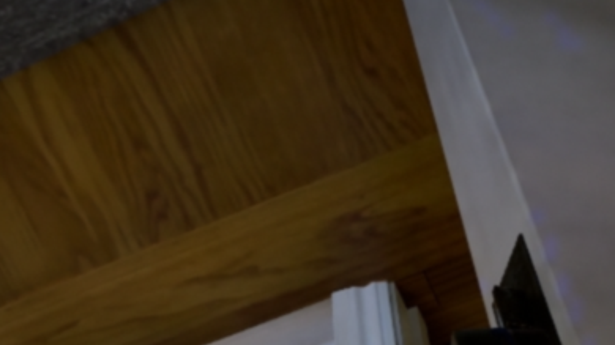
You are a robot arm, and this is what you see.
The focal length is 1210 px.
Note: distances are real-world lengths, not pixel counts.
Quick check: how far is the spot at pixel 428,278 from the spot at pixel 183,155?
0.31 m.

What is the Euclidean distance between the spot at pixel 174,307 and the spot at pixel 354,103?
0.32 m.

What's the straight distance from the spot at pixel 74,285 over to the spot at pixel 311,7?
0.42 m.

The spot at pixel 174,307 is less than 0.6 m from camera, true? (yes/no)
No.

From this vantage point, how far off is the spot at pixel 376,221?
1.33 m.

How far back from the lens is the spot at pixel 74,285?
1.36 m.

Depth of the spot at pixel 428,278 from the viewer?
1.36 m.

Along the viewing direction, how far away is the spot at pixel 183,155?
1.30 m.

